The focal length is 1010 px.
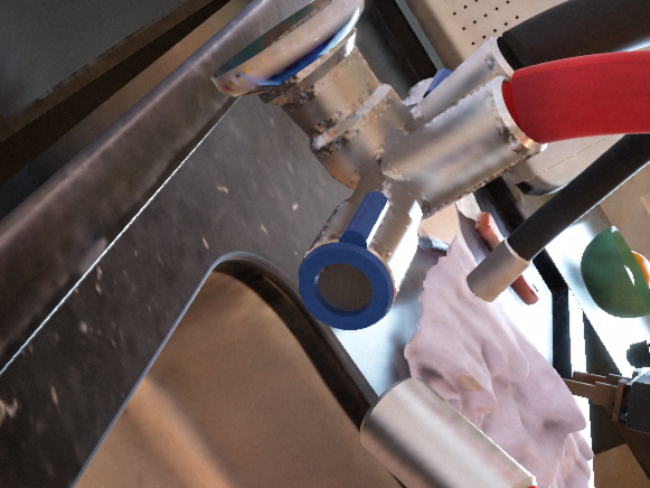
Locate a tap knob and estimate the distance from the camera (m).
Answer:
[347, 281], 0.248 m

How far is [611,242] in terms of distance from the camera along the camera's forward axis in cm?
134.0

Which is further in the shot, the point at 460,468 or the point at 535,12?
the point at 535,12

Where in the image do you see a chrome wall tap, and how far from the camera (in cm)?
[473,129], 26.3 cm

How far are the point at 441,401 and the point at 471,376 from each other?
505 millimetres

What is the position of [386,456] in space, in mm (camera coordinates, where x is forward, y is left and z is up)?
(258, -16, -54)

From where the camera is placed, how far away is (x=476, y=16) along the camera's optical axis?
1.142m

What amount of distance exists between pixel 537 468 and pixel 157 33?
1.280 metres

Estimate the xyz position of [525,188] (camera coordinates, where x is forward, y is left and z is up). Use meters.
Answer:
(1.215, -0.241, 0.067)

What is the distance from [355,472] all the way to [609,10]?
19.53 inches

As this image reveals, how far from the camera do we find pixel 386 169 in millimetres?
283

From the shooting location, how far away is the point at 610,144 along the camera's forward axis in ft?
3.849

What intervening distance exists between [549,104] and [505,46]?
47 millimetres

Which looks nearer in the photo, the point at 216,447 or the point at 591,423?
the point at 216,447

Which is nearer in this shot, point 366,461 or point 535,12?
point 366,461

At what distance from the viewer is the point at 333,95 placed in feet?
0.926

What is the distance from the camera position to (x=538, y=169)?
120.1cm

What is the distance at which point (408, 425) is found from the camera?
0.254m

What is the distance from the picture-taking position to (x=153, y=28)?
6.042ft

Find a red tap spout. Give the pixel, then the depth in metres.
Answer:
(406, 420), 0.255 metres
